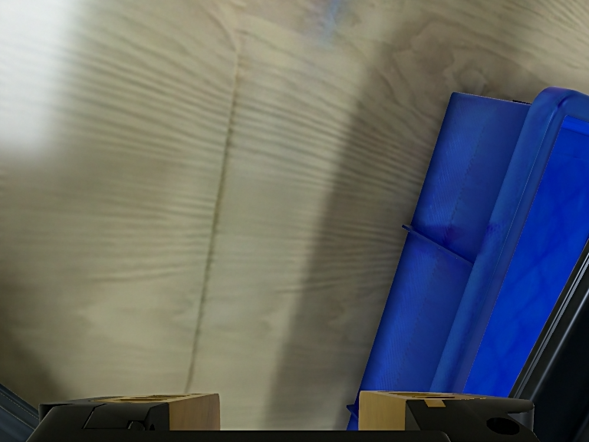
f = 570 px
(1) Camera-to-spot at x=469, y=286 range?
Solution: 0.342 m
(2) Camera-to-spot at x=7, y=423 range?
Solution: 0.309 m
(3) Camera-to-spot at x=508, y=315 range?
Solution: 0.504 m
(4) Camera-to-spot at x=449, y=273 range?
Solution: 0.373 m
(5) Camera-to-spot at x=580, y=438 range?
Solution: 0.277 m
(6) Camera-to-spot at x=397, y=423 range?
Solution: 0.123 m
